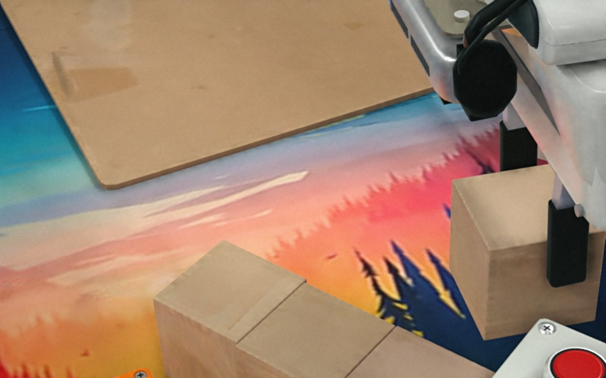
[request] Say the depth of the spot at pixel (245, 39).
[reply] roughly 985 mm
[request] Is the wooden block seen at (332, 334) at a shallower depth than the spot at pixel (362, 144)? Return a boolean.
[reply] true
[request] The spot at pixel (508, 298) or the spot at pixel (262, 231), farther from camera?
[reply] the spot at pixel (262, 231)
[request] Which object lies further away from the lens, the spot at pixel (241, 265) or the spot at pixel (308, 133)?
[reply] the spot at pixel (308, 133)
[request] The spot at pixel (216, 287) is how far from the camera?
[reply] roughly 685 mm
[request] Now find how far the spot at pixel (216, 287) is from the wooden block seen at (332, 334).
[reply] roughly 72 mm
